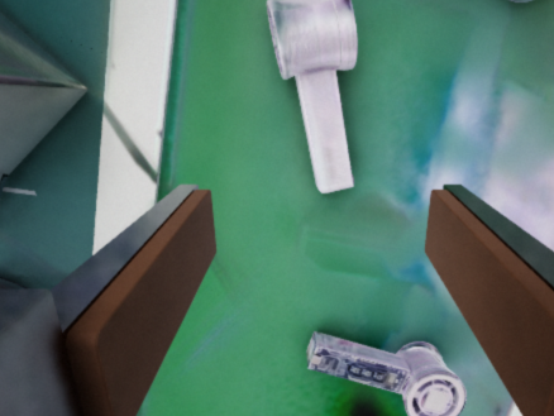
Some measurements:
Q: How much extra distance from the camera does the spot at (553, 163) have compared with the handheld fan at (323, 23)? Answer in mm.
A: 99mm.
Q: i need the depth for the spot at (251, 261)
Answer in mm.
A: 351mm.
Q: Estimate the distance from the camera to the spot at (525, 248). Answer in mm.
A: 51mm.
